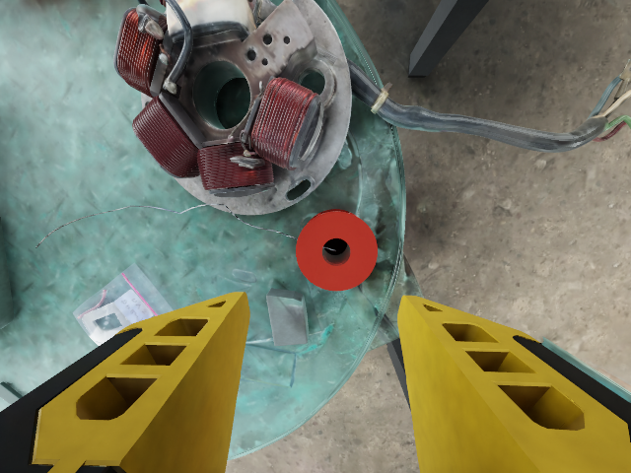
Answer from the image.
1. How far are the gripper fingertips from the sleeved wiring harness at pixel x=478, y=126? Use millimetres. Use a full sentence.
The distance from the fingertips to the sleeved wiring harness at pixel x=478, y=126 is 137 millimetres.
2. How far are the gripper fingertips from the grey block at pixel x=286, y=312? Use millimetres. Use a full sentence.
The distance from the fingertips to the grey block at pixel x=286, y=312 is 71 millimetres.
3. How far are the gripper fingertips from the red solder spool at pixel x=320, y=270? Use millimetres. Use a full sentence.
The distance from the fingertips to the red solder spool at pixel x=320, y=270 is 46 millimetres.
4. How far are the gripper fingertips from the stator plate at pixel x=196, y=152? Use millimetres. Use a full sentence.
The distance from the fingertips to the stator plate at pixel x=196, y=152 is 97 millimetres.
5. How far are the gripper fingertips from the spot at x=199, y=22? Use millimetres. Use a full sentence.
The distance from the fingertips to the spot at x=199, y=22 is 131 millimetres.
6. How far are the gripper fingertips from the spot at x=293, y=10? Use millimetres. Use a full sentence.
The distance from the fingertips to the spot at x=293, y=10 is 127 millimetres.
